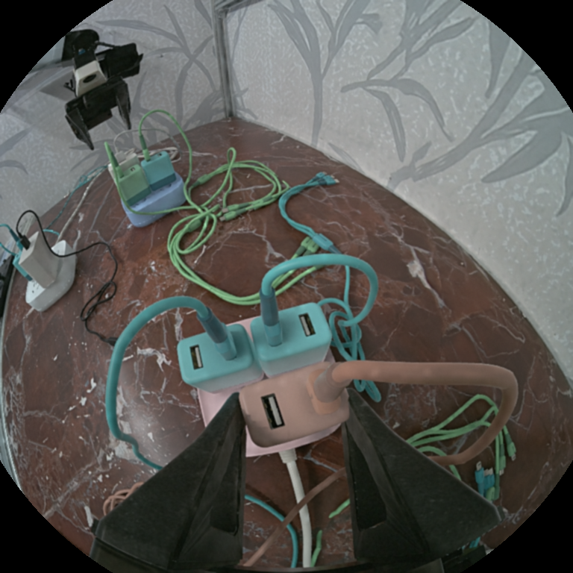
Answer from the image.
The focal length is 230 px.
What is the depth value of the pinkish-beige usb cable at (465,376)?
about 0.025 m
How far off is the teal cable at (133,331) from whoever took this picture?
about 0.053 m
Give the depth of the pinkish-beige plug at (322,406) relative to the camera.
about 0.062 m
